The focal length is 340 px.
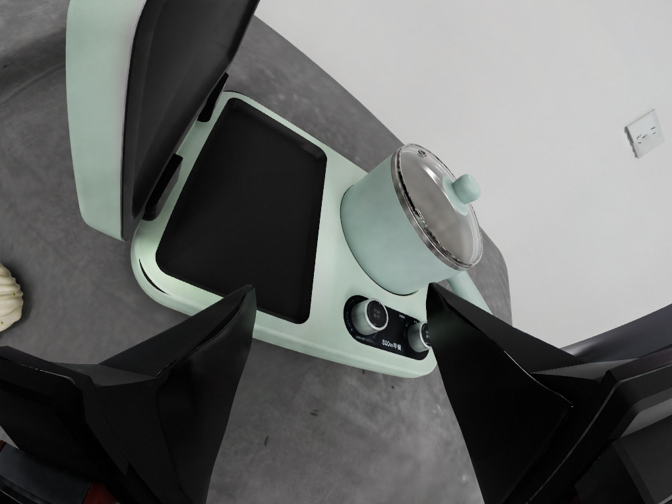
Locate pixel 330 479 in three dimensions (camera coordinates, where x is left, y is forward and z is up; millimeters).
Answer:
(5, 290, -231)

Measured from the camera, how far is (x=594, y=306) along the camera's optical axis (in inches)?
36.55

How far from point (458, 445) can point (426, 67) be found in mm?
683

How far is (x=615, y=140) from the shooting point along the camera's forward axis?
21.65 inches

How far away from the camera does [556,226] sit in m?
0.77

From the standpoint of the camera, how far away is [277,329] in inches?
10.45

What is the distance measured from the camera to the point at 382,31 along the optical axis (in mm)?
559

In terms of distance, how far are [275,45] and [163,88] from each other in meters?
0.52

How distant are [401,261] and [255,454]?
9.19 inches

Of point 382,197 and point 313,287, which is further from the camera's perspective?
point 382,197

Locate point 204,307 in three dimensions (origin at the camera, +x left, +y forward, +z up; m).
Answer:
(0.097, 0.233, -0.040)

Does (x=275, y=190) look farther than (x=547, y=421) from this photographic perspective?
Yes

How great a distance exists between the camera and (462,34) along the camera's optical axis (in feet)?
1.71

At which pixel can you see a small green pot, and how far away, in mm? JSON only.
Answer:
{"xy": [394, 229], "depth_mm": 324}

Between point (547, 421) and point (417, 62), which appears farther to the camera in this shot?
point (417, 62)

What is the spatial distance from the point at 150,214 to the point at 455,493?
518 mm

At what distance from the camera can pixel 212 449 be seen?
0.07 m

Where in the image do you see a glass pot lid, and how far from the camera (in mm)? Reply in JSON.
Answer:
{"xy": [428, 179], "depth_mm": 332}

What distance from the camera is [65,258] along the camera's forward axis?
21.8 cm
